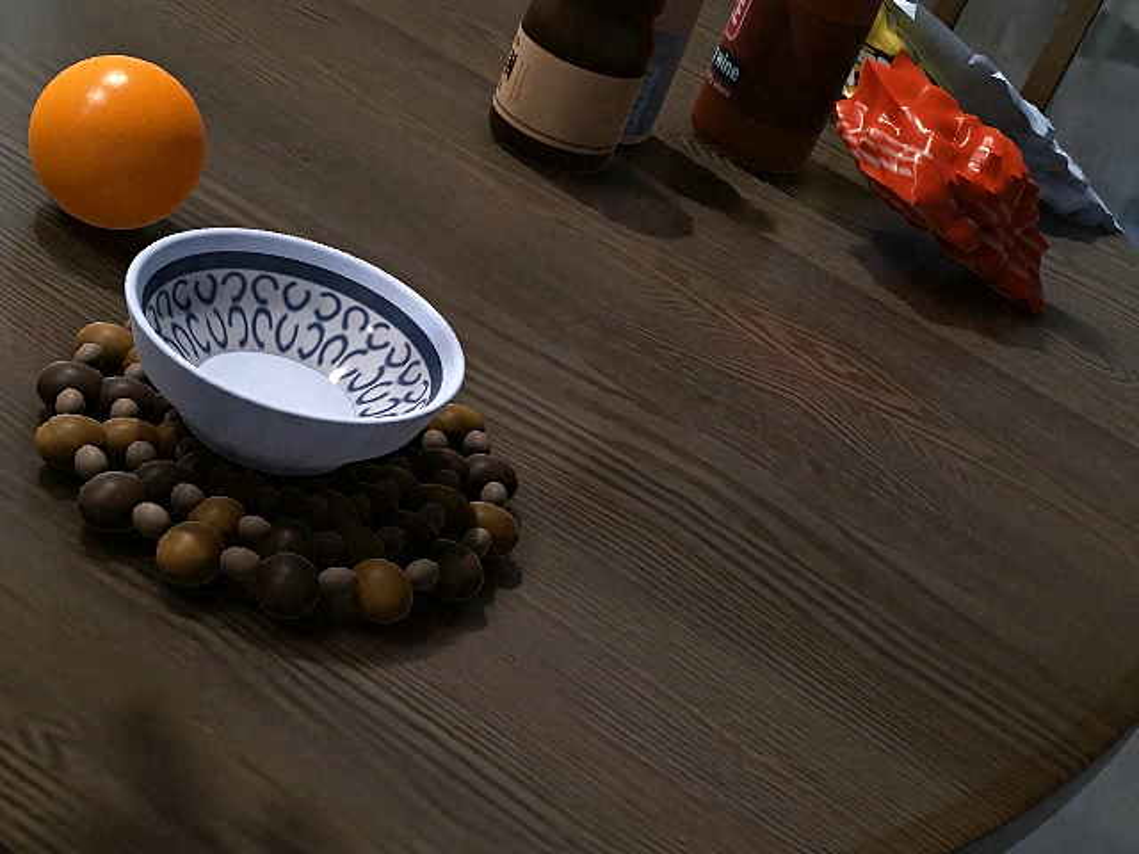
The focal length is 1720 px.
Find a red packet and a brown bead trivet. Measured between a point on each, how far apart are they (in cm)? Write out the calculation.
Red packet: pixel (979, 196), depth ≈ 78.0 cm
Brown bead trivet: pixel (408, 477), depth ≈ 50.2 cm
Offset in the image plane ≈ 26.2 cm
Depth offset = 78.0 − 50.2 = 27.8 cm
Total distance = √(offset in the image plane² + depth offset²) = √(26.2² + 27.8²) = 38.2 cm
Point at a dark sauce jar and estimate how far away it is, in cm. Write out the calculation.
Pixel: (547, 116)
Edges: (541, 165), (599, 5)
Span in the image = √((599 − 541)² + (165 − 5)²) = 170 px
Real span ≈ 7.5 cm
Depth = focal length × real span ÷ span in the image = 1720 × 7.5 ÷ 170 = 75.9 cm
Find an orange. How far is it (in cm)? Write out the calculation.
Pixel: (95, 121)
Edges: (28, 142), (205, 142)
Span in the image = 205 − 28 = 177 px
Real span ≈ 5.7 cm
Depth = focal length × real span ÷ span in the image = 1720 × 5.7 ÷ 177 = 55.4 cm
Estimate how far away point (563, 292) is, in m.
0.675
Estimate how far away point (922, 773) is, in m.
0.500
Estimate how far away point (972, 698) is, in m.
0.542
